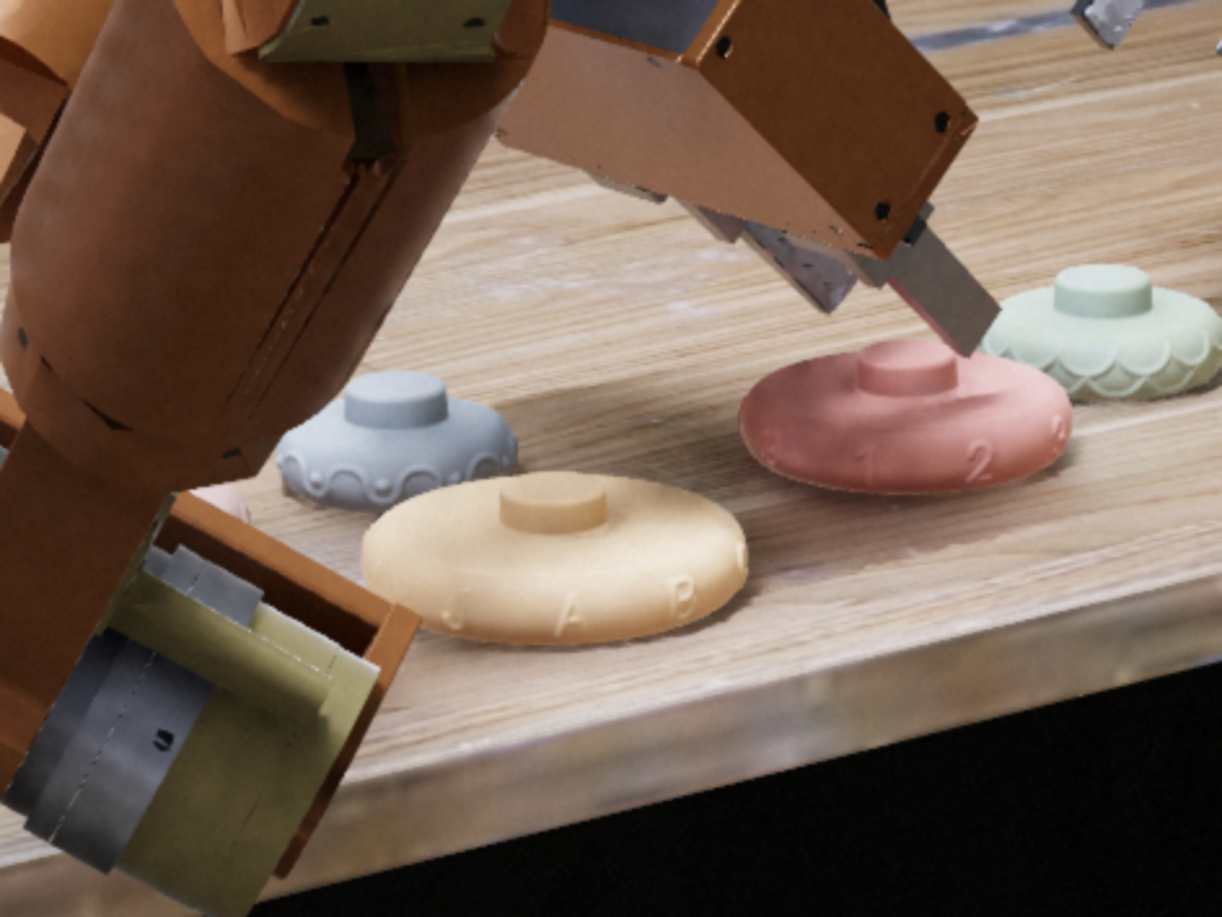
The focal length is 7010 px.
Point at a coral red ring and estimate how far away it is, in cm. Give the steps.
Location: (904, 444)
Edge pixels: (737, 417), (1071, 417)
Size in the image = 1071 - 737 = 334 px
True size ≈ 8.6 cm
Depth = focal length · true size / size in the image = 7010 · 8.6 / 334 = 180.5 cm
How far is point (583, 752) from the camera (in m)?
1.62
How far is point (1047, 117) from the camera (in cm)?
215.3
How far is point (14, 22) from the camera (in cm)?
143.3
